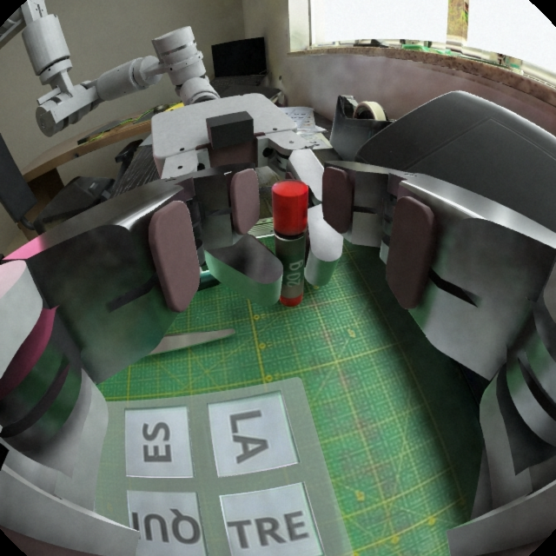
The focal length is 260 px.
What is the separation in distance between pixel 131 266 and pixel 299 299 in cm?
15.4

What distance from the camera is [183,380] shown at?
0.161 metres

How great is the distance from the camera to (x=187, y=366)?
0.168m

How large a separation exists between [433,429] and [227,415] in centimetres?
13.5

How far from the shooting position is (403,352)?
16.7 cm

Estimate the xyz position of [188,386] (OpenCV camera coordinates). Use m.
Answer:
(-0.061, 0.074, 0.158)

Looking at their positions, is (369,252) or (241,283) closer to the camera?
(241,283)

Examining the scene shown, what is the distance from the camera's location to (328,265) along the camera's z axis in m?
0.163

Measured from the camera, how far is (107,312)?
49 millimetres

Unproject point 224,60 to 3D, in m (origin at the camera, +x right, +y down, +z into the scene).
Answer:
(-0.334, -1.360, 1.187)

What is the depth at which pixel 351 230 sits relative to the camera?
11.0cm

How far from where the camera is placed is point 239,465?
12.2 centimetres

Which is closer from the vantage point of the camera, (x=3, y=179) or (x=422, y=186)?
(x=422, y=186)

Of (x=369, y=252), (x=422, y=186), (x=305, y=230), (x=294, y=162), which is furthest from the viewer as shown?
(x=369, y=252)

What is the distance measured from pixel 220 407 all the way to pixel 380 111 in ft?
1.323

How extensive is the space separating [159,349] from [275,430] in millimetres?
100

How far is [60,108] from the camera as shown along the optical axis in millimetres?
313

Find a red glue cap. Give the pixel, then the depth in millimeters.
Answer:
[285,204], 129 millimeters
